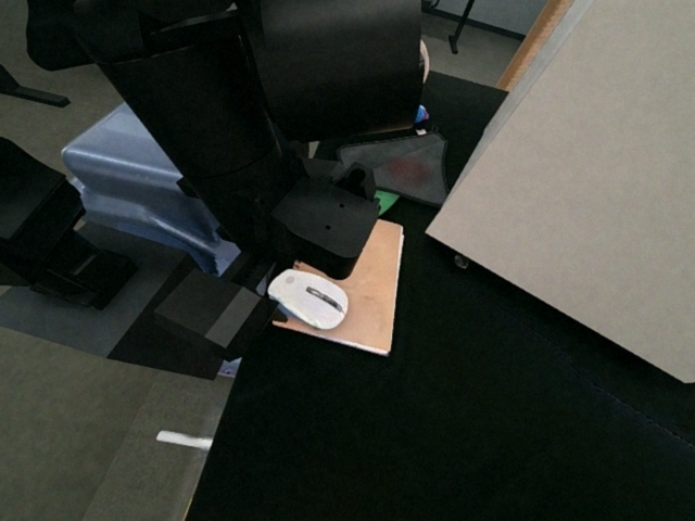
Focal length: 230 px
distance camera the white computer mouse at pixel (297,294)
(in mm) Just the number. 263
Find the depth of the surface at (129,268). (in mm) Just the number. 280
Which one is more in the foreground, the surface at (236,485) or the surface at (213,67)? surface at (213,67)
Looking at this photo, would you say the surface at (621,375) is nearer to the camera than the surface at (429,456)? Write 1 for yes and 0 for no. 0
What's the camera depth reading for the surface at (337,358), in mm? Just the number. 276
How far from the camera would you say the surface at (228,484) is, in mm? Just the number. 208
Using depth, how far is the white computer mouse at pixel (297,294) from the surface at (236,485), in mm? Just the number. 177
Kindly provide the distance between the surface at (429,456) and the surface at (228,484). (in mm) Just the number. 195
